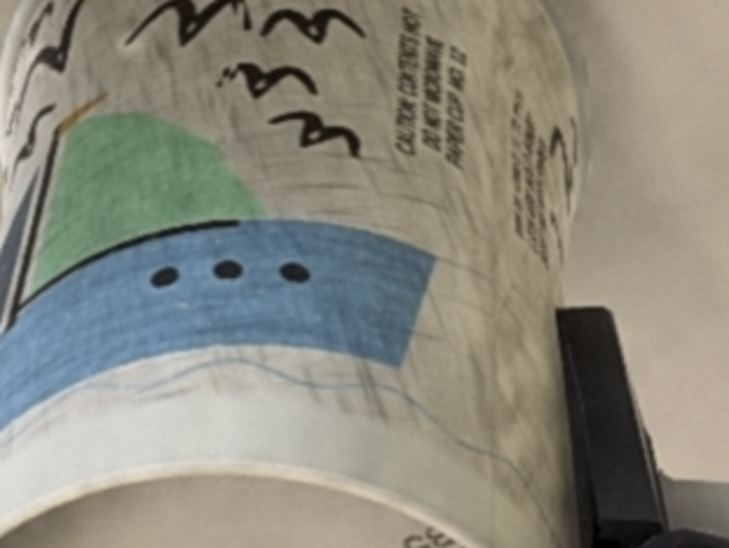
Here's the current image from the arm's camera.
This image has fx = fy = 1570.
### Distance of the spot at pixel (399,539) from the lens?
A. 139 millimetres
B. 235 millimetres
A

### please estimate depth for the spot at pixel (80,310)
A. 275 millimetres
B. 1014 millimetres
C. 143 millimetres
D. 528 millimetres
C

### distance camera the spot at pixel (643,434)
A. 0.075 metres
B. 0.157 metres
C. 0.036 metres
B

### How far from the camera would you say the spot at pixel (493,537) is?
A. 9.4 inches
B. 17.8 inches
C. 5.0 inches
C

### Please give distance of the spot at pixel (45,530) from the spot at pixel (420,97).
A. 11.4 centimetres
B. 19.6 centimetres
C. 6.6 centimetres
C

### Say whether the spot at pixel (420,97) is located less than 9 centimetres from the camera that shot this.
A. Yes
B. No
B

